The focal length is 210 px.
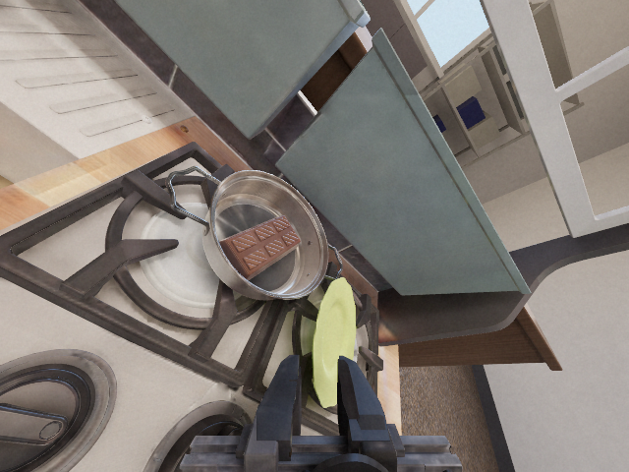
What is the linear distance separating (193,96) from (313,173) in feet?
0.47

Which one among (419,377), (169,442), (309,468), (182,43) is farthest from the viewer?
(419,377)

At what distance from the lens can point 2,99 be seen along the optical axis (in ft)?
0.40

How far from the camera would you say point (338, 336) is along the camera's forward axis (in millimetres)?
188

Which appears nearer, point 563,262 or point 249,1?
point 249,1

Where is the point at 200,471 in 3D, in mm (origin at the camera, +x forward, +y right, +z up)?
(73, -39, -81)

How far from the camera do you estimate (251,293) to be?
0.435ft

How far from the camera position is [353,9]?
0.346 ft

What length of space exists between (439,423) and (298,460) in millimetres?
1787

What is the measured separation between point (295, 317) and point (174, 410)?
8.9 centimetres

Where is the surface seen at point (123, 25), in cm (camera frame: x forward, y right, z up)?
(18.1, -16.4, 18.1)

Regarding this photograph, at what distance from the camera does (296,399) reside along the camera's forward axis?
90 millimetres

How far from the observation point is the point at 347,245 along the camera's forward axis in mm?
286

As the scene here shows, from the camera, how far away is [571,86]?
0.462ft

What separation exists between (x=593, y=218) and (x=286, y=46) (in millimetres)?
291

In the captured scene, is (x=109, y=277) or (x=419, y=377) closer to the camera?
(x=109, y=277)

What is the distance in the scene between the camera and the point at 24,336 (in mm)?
89
